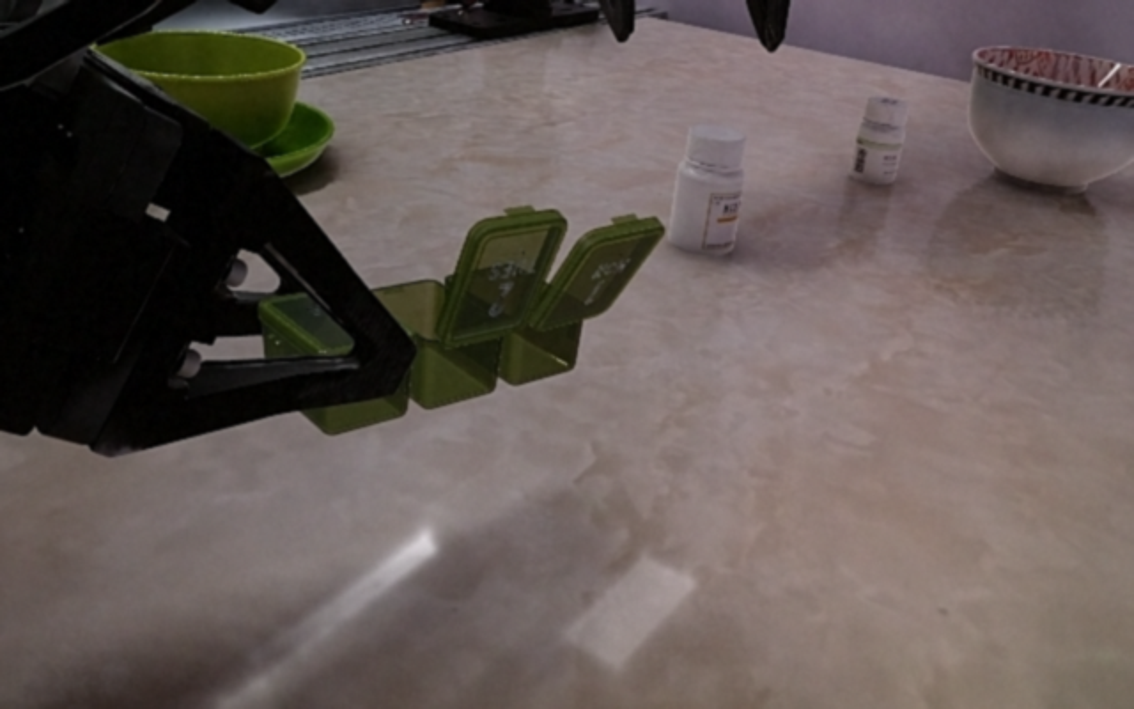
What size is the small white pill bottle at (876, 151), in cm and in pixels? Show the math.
True span: about 3.6 cm
Edge pixels: (870, 182), (883, 124)
Span in the image = sqrt((883 - 870)^2 + (182 - 124)^2) = 59 px
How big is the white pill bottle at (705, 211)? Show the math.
True span: about 4.5 cm
Edge pixels: (699, 254), (712, 165)
Span in the image = sqrt((712 - 699)^2 + (254 - 165)^2) = 90 px
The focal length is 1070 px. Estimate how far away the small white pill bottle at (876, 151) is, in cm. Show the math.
Depth = focal length * true span / span in the image = 1070 * 3.6 / 59 = 65.3 cm
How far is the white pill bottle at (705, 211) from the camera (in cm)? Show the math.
Depth = focal length * true span / span in the image = 1070 * 4.5 / 90 = 53.5 cm
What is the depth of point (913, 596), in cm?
31.0
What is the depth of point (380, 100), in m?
0.745
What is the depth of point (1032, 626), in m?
0.303
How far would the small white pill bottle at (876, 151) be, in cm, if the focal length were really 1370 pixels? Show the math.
Depth = focal length * true span / span in the image = 1370 * 3.6 / 59 = 83.6 cm
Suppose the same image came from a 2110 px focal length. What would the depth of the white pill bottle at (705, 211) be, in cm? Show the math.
Depth = focal length * true span / span in the image = 2110 * 4.5 / 90 = 105.5 cm
